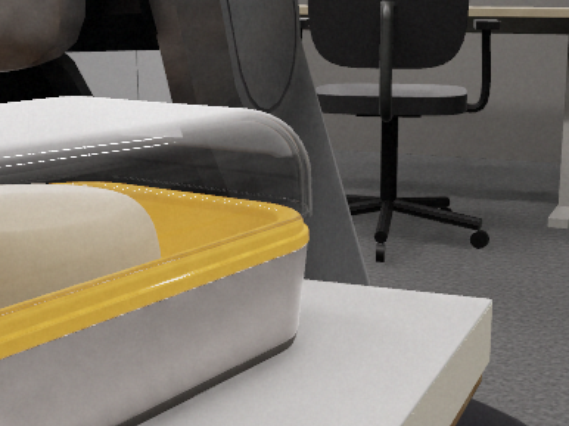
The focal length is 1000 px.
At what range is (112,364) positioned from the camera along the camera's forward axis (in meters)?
0.195

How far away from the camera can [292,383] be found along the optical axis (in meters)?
0.229

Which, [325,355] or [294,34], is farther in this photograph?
[294,34]

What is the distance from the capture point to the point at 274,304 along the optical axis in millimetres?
240

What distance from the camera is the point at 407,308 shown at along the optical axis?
28.4 centimetres

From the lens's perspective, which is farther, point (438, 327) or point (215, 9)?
point (215, 9)

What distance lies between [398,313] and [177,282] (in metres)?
0.092

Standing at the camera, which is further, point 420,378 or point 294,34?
point 294,34

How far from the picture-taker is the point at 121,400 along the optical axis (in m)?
0.200

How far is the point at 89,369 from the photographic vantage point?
0.190 m

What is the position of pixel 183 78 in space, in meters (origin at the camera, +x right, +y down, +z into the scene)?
(-0.051, -0.068, 0.519)

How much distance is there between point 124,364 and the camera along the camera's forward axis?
198 mm

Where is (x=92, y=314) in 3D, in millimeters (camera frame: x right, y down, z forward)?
(-36, 19, 188)

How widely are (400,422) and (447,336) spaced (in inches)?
2.25

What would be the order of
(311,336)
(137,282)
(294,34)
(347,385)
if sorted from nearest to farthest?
(137,282), (347,385), (311,336), (294,34)

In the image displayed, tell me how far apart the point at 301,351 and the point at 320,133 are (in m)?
0.432

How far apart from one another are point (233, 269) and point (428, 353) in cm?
5.8

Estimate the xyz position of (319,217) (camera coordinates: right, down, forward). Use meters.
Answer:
(0.024, 0.003, 0.681)

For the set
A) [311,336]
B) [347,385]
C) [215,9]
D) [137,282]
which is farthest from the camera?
[215,9]

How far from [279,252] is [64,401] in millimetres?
69

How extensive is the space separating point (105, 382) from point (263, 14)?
391mm

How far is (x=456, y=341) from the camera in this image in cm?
25.6

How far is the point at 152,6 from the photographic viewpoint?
1.644 feet
